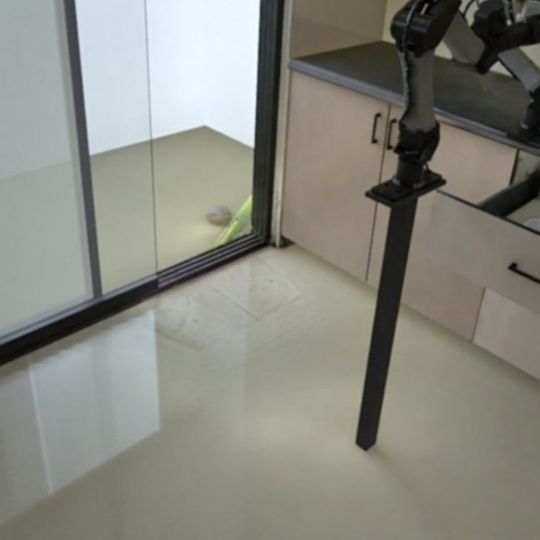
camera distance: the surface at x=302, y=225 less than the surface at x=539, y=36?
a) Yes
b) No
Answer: b
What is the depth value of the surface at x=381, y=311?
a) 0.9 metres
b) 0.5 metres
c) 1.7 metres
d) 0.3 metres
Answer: c
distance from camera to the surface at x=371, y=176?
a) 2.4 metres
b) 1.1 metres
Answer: a
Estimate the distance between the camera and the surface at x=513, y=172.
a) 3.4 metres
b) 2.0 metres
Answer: b
